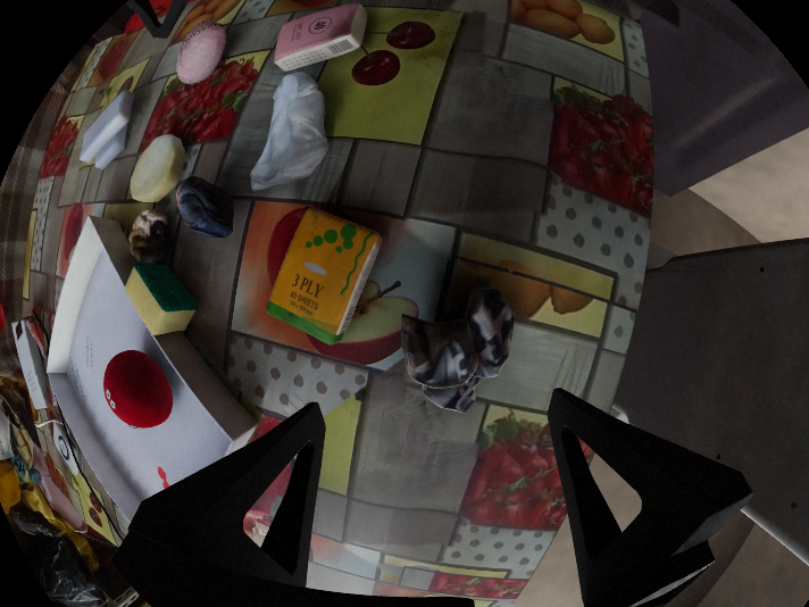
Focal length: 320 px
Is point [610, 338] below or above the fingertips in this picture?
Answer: In the picture, point [610, 338] is above the fingertips.
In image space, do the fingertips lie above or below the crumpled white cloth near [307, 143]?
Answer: The fingertips appear below the crumpled white cloth near [307, 143] in the picture.
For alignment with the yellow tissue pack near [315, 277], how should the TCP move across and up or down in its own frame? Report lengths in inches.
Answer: The in-plane displacement from the gripper axis to the yellow tissue pack near [315, 277] amounts to 2.8 inches to the left and 0.8 inches up.
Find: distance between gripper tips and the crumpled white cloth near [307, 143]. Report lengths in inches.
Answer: Right now, the crumpled white cloth near [307, 143] is 7.7 inches from the gripper tips.
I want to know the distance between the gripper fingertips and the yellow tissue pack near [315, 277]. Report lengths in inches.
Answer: Distance from the claw tips to the yellow tissue pack near [315, 277] is estimated at 4.6 inches.
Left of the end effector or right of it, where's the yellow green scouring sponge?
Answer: The lateral correction needed for the yellow green scouring sponge is to the left.
